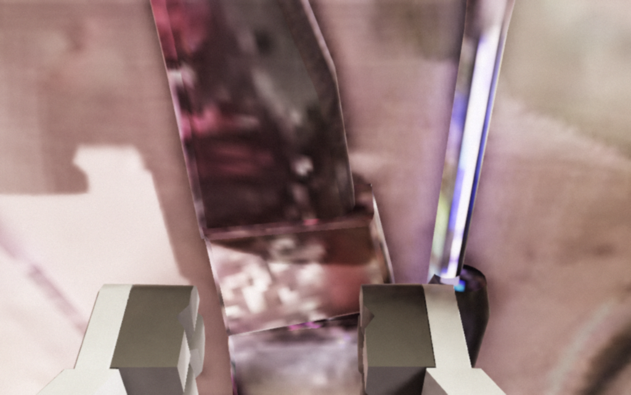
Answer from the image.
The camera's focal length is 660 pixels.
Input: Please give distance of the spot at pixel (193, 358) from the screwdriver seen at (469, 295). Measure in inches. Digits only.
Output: 2.1
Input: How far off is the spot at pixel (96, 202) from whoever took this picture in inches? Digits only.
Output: 5.1
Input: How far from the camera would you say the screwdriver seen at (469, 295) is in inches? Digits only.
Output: 5.0
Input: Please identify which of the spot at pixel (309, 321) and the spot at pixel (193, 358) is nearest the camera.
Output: spot at pixel (193, 358)
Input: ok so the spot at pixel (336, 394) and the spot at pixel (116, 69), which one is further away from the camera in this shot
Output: spot at pixel (336, 394)
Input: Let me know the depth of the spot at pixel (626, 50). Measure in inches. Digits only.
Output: 4.4
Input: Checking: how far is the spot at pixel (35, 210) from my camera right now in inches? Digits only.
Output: 5.1
